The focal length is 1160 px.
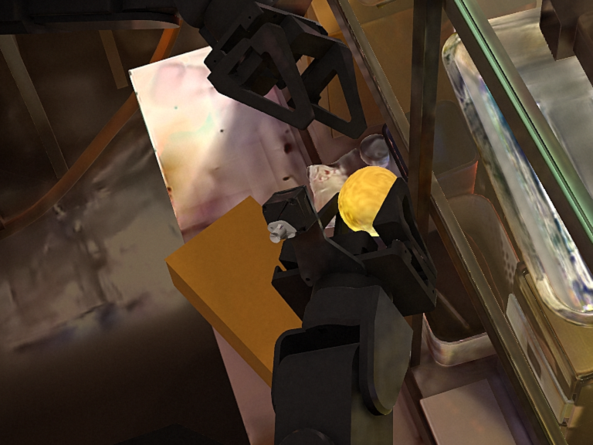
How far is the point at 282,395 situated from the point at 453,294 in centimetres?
49.6

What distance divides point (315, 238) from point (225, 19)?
242 millimetres

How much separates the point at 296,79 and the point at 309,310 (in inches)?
7.47

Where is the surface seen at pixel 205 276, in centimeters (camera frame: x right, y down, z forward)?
(-10.1, 6.0, 129.1)

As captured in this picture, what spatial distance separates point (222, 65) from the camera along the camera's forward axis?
88.8 centimetres

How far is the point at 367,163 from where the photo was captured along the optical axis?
1285mm

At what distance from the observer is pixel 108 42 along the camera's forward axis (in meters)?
2.351

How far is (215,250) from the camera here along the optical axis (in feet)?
4.289

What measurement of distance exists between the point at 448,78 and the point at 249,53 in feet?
0.624

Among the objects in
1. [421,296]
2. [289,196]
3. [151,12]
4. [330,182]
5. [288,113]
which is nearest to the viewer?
[289,196]

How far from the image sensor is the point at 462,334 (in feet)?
3.952

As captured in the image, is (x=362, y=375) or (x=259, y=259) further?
(x=259, y=259)

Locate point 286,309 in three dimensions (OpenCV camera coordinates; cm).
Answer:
(-1.0, 9.4, 126.0)

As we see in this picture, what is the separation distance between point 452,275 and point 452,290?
0.017 meters

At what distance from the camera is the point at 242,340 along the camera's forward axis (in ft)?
4.081

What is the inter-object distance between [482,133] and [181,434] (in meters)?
0.972

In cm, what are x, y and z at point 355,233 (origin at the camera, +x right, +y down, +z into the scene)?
(4.1, 0.8, 80.6)

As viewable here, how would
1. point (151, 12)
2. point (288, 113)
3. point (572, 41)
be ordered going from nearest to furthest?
1. point (572, 41)
2. point (288, 113)
3. point (151, 12)

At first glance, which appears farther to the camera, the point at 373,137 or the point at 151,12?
the point at 373,137

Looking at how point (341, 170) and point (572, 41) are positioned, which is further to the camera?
point (341, 170)

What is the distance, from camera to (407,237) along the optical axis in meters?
0.804

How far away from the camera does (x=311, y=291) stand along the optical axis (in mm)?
823

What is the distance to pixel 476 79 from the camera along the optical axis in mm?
1020
